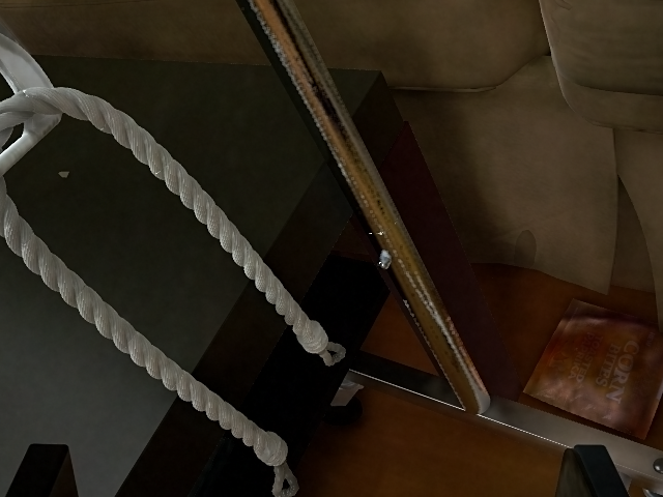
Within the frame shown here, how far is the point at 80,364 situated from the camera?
1.480 ft

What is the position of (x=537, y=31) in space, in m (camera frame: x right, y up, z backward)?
(0.158, 0.166, -0.610)

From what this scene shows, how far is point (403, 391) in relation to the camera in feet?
2.44

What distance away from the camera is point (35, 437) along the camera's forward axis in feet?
1.41

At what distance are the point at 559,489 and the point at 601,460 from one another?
13 mm

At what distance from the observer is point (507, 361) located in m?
0.79

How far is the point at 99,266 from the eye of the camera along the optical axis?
1.634 feet

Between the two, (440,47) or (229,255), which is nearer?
(229,255)

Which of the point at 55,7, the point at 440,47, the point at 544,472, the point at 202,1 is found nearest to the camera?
the point at 440,47

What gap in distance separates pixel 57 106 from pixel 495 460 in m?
0.61

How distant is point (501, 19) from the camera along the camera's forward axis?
0.59m

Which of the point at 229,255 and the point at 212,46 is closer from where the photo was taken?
the point at 229,255

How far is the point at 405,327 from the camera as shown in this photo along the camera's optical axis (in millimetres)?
941

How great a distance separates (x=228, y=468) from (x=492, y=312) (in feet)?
1.28

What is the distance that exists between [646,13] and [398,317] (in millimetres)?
530

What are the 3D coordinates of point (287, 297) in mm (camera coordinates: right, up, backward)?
(-25, -28, -452)

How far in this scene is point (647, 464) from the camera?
62.0 centimetres

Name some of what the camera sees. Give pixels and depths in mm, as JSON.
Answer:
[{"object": "snack packet", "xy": [627, 366], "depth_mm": 783}, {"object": "white hanger", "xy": [12, 58], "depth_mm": 354}, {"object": "twisted cord", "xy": [10, 114], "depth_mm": 328}, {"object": "clothes rack", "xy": [345, 145], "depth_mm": 451}]
